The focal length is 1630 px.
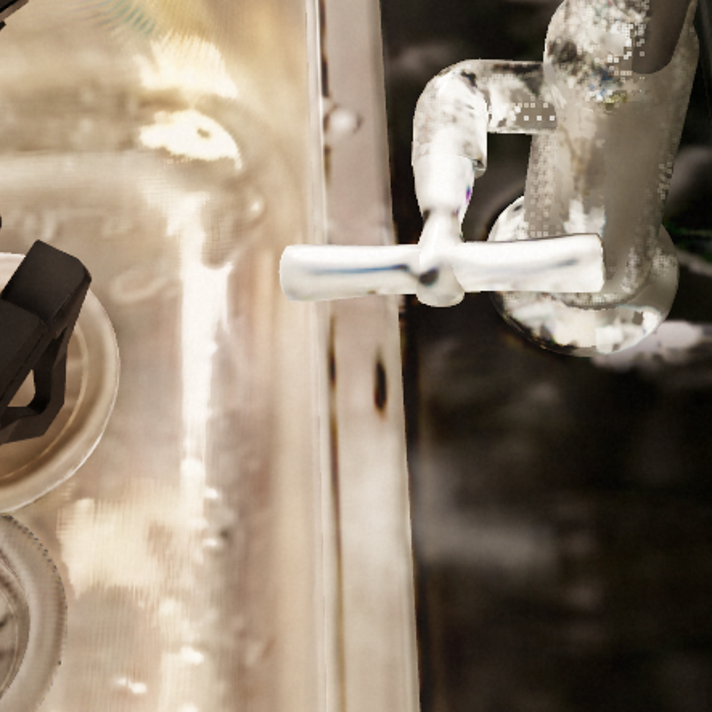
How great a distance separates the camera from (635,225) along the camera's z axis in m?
0.33

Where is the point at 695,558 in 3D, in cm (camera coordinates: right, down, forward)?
(6.9, 4.1, 33.4)

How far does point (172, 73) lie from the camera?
0.60m

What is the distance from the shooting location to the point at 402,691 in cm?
32.0

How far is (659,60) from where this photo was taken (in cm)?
28.2

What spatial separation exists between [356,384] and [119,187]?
285mm

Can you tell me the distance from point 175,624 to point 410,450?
0.21 metres

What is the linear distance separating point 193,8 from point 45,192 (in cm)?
9.7

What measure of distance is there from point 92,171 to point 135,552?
0.498 feet

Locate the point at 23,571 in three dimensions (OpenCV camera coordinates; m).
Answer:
(-0.110, 0.071, 0.546)

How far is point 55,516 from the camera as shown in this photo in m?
0.56

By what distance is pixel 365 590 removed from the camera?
33.0 centimetres

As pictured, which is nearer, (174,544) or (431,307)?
(431,307)

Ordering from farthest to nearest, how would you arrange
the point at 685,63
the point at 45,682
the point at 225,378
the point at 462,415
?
the point at 225,378, the point at 45,682, the point at 462,415, the point at 685,63

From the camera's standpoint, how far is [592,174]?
30.8 centimetres

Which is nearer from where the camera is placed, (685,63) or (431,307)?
(685,63)

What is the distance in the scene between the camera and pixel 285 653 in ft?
1.70
